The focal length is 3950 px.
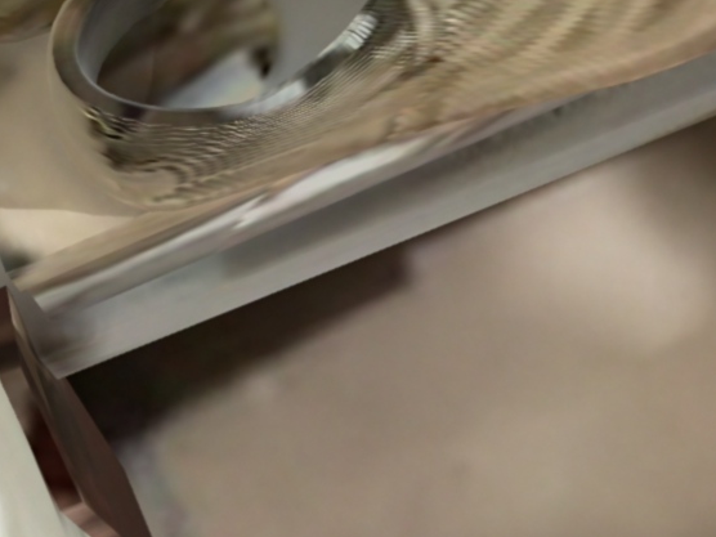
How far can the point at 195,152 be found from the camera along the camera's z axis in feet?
3.63

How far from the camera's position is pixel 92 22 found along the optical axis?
3.605 ft

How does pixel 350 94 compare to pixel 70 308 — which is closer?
pixel 350 94

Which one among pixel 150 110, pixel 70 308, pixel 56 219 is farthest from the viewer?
pixel 70 308

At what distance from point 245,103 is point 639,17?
4.58 inches

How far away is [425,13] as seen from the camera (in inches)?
42.46

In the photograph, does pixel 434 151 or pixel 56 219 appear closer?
pixel 56 219

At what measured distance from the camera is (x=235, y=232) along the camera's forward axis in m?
1.26

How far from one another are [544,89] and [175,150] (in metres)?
0.12

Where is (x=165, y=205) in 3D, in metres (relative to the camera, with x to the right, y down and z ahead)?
(-0.056, -0.018, 1.149)

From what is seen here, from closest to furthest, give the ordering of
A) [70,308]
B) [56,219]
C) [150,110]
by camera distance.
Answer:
1. [150,110]
2. [56,219]
3. [70,308]

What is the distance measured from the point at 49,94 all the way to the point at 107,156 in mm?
70

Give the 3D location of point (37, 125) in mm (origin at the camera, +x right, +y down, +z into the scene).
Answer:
(-95, -42, 1169)

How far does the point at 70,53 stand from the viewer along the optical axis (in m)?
1.08

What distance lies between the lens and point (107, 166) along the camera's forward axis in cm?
111.8

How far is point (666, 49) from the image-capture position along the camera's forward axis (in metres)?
1.14

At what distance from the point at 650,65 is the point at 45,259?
0.613 ft

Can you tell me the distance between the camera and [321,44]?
1144 mm

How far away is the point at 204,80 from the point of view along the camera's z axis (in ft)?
3.74

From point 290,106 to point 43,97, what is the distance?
10.6cm

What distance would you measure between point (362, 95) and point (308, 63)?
0.96 inches

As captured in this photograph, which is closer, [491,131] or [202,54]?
[202,54]

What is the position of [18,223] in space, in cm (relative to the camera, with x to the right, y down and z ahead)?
(-10.0, -1.3, 116.5)
